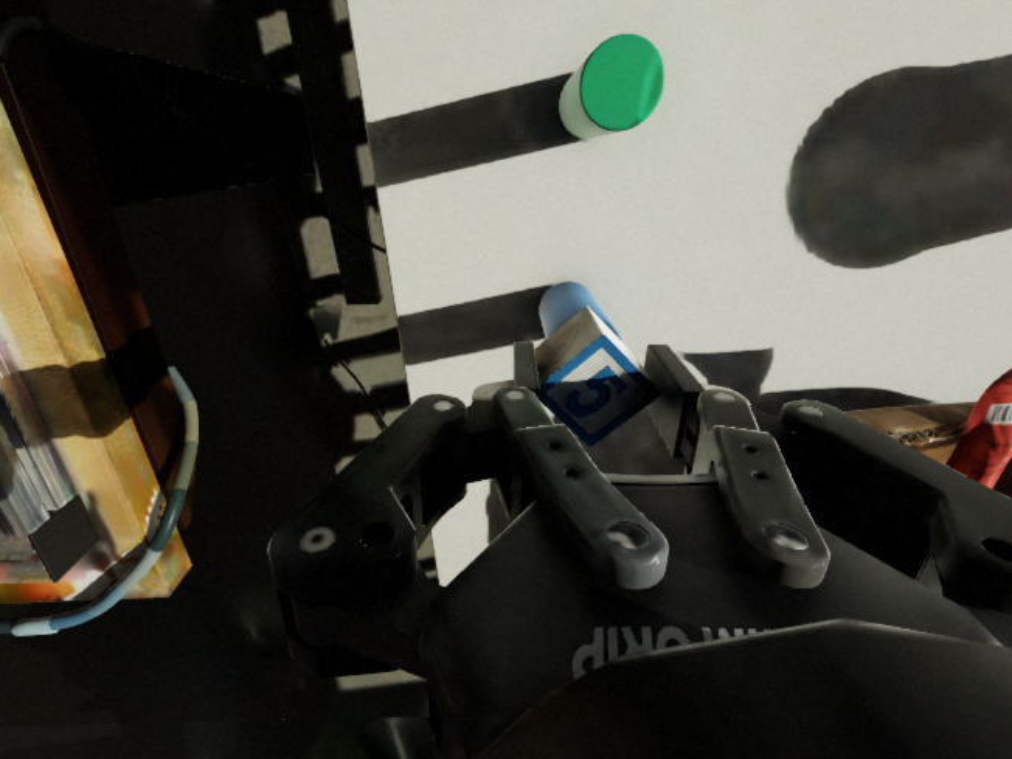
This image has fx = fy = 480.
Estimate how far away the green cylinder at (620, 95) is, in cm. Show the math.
Physical size ≈ 2.8 cm
Edges: (583, 63), (647, 118)
Size in the image = √((647 - 583)² + (118 - 63)²) = 84 px
Depth = focal length · physical size / size in the image = 480 · 2.8 / 84 = 16.0 cm
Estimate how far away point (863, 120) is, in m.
0.22
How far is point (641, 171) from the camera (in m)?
0.23
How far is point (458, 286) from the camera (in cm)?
25.2
